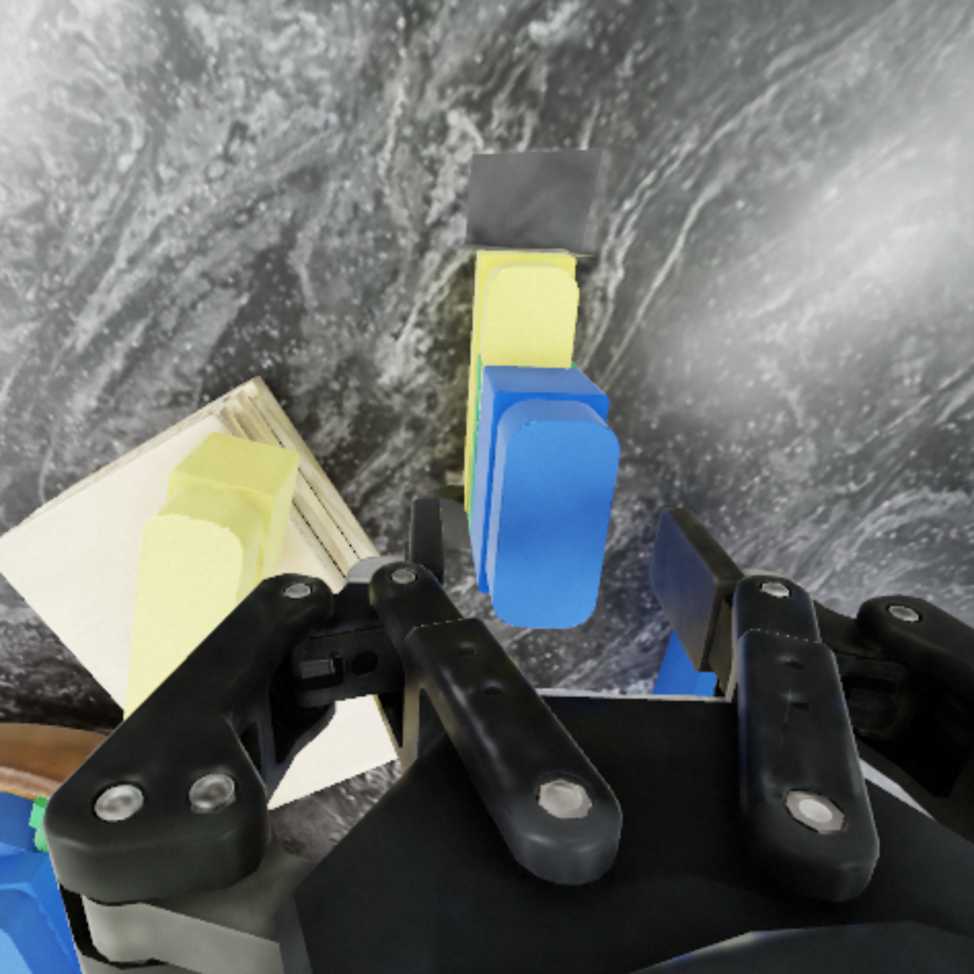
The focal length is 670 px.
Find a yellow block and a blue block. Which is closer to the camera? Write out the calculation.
Yellow block: pixel (518, 321), depth ≈ 21.2 cm
Blue block: pixel (529, 533), depth ≈ 17.8 cm
Compare the depths: 17.8 < 21.2
Answer: blue block
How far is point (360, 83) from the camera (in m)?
0.240
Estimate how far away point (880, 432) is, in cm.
27.8
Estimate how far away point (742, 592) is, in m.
0.119
